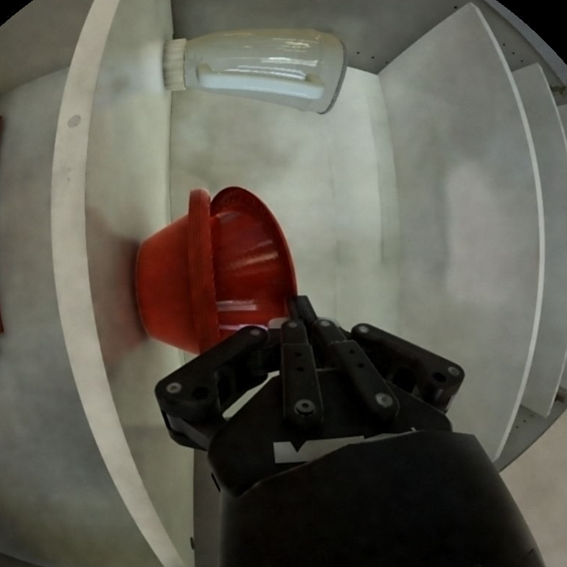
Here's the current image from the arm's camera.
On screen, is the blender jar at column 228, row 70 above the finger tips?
yes
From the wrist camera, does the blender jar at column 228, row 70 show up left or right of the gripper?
left
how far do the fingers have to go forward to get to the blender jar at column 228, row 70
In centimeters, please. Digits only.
18.8
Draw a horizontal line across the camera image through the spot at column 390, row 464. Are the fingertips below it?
no
